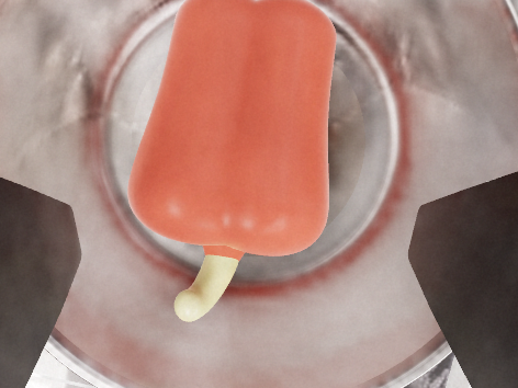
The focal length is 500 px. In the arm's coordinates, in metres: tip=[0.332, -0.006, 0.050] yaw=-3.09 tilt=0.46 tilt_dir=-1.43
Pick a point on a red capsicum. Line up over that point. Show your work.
Red capsicum: pixel (254, 64)
Where the gripper would land: (245, 217)
Gap right in the picture ≈ 0.002 m
Gap up in the picture ≈ 0.032 m
Picture right, in the arm's axes = (cos(yaw), sin(yaw)) = (cos(-3.09), sin(-3.09)) = (-0.999, -0.052)
Picture up, in the arm's axes = (-sin(yaw), cos(yaw)) = (0.052, -0.999)
Move = gap right · picture right + gap up · picture up = 0.002 · (-0.999, -0.052) + 0.032 · (0.052, -0.999) = (0.000, -0.032) m
New position = tip + move = (0.332, -0.006) + (0.000, -0.032) = (0.332, -0.038) m
Distance to move = √(0.000² + (-0.032)²) = 0.032 m
Lined up to begin with (within 0.02 m)? 0.032 ≥ 0.02, so no
